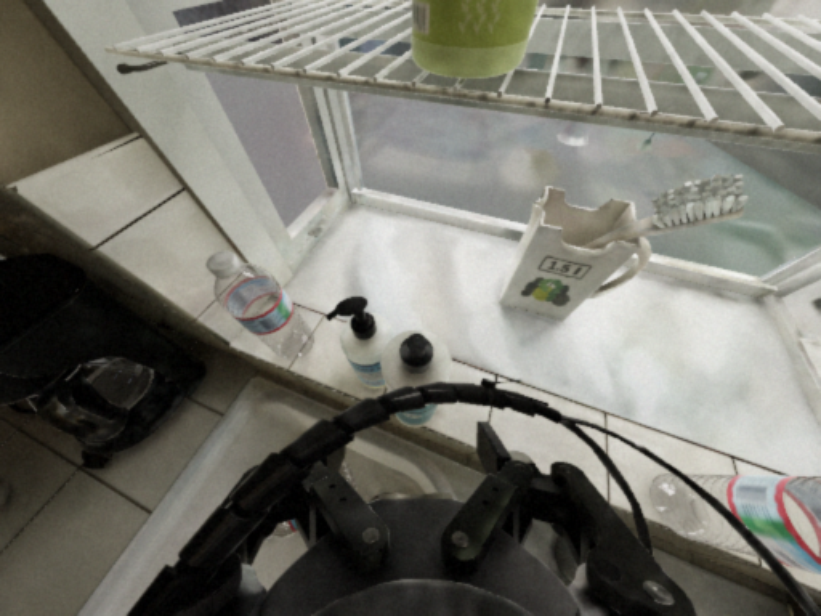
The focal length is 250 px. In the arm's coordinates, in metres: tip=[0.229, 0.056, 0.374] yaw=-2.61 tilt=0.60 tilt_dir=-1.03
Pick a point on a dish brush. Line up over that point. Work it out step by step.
Dish brush: pixel (682, 215)
Spot straight below the gripper: (412, 451)
Offset right in the image ≈ 0.262 m
Offset up in the image ≈ 0.183 m
Image right, in the arm's axes = (cos(yaw), sin(yaw)) = (cos(-2.61), sin(-2.61)) = (-0.862, -0.507)
Image up, in the arm's axes = (-sin(yaw), cos(yaw)) = (0.507, -0.862)
Move = offset right * image right + offset up * image up = 0.262 * (-0.862, -0.507) + 0.183 * (0.507, -0.862) = (-0.133, -0.291) m
Target = tip + move = (0.229, 0.056) + (-0.133, -0.291) = (0.096, -0.235) m
Length of the move = sqrt((-0.133)^2 + (-0.291)^2) = 0.320 m
Lined up to begin with (within 0.02 m)? 0.320 >= 0.02, so no
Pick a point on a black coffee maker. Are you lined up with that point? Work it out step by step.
Black coffee maker: pixel (72, 329)
Spot straight below the gripper: (412, 451)
Offset right in the image ≈ -0.400 m
Offset up in the image ≈ 0.113 m
Image right, in the arm's axes = (cos(yaw), sin(yaw)) = (cos(-2.61), sin(-2.61)) = (-0.862, -0.507)
Image up, in the arm's axes = (-sin(yaw), cos(yaw)) = (0.507, -0.862)
Move = offset right * image right + offset up * image up = -0.400 * (-0.862, -0.507) + 0.113 * (0.507, -0.862) = (0.402, 0.105) m
Target = tip + move = (0.229, 0.056) + (0.402, 0.105) = (0.631, 0.161) m
Length of the move = sqrt(0.402^2 + 0.105^2) = 0.415 m
Lined up (within 0.02 m)? 0.415 >= 0.02, so no
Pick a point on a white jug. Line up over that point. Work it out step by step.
White jug: pixel (555, 291)
Spot straight below the gripper: (412, 451)
Offset right in the image ≈ 0.219 m
Offset up in the image ≈ 0.205 m
Image right, in the arm's axes = (cos(yaw), sin(yaw)) = (cos(-2.61), sin(-2.61)) = (-0.862, -0.507)
Image up, in the arm's axes = (-sin(yaw), cos(yaw)) = (0.507, -0.862)
Move = offset right * image right + offset up * image up = 0.219 * (-0.862, -0.507) + 0.205 * (0.507, -0.862) = (-0.085, -0.288) m
Target = tip + move = (0.229, 0.056) + (-0.085, -0.288) = (0.144, -0.232) m
Length of the move = sqrt((-0.085)^2 + (-0.288)^2) = 0.300 m
Lined up to begin with (within 0.02 m)? 0.300 >= 0.02, so no
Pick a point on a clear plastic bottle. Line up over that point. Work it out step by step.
Clear plastic bottle: pixel (239, 294)
Spot straight below the gripper: (412, 451)
Offset right in the image ≈ -0.183 m
Offset up in the image ≈ 0.131 m
Image right, in the arm's axes = (cos(yaw), sin(yaw)) = (cos(-2.61), sin(-2.61)) = (-0.862, -0.507)
Image up, in the arm's axes = (-sin(yaw), cos(yaw)) = (0.507, -0.862)
Move = offset right * image right + offset up * image up = -0.183 * (-0.862, -0.507) + 0.131 * (0.507, -0.862) = (0.224, -0.020) m
Target = tip + move = (0.229, 0.056) + (0.224, -0.020) = (0.453, 0.036) m
Length of the move = sqrt(0.224^2 + (-0.020)^2) = 0.225 m
Lined up to begin with (within 0.02 m)? 0.225 >= 0.02, so no
